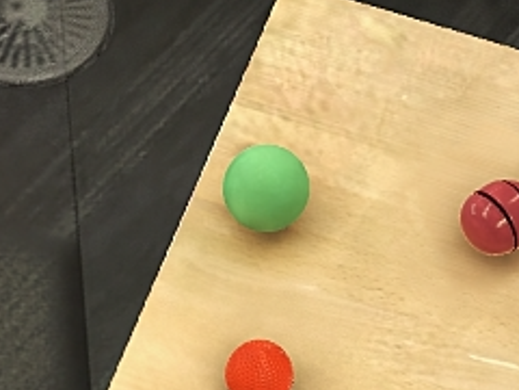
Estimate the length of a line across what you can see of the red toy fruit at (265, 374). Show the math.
Physical size ~ 4.5 cm
Edge pixels: (225, 374), (294, 374)
Size in the image = 294 - 225 = 69 px
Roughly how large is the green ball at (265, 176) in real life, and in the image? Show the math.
Physical size ~ 5.9 cm
Edge pixels: (265, 145), (265, 231)
Size in the image = 231 - 145 = 86 px
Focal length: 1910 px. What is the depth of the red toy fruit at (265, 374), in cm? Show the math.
Distance = focal length * physical size / size in the image = 1910 * 4.5 / 69 = 124.6 cm
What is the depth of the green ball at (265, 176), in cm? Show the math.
Distance = focal length * physical size / size in the image = 1910 * 5.9 / 86 = 131.0 cm
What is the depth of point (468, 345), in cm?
130.6
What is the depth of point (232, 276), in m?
1.328
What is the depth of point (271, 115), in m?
1.391
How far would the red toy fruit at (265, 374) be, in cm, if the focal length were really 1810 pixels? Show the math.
Distance = focal length * physical size / size in the image = 1810 * 4.5 / 69 = 118.0 cm
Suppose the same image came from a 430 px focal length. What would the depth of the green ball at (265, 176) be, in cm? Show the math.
Distance = focal length * physical size / size in the image = 430 * 5.9 / 86 = 29.5 cm
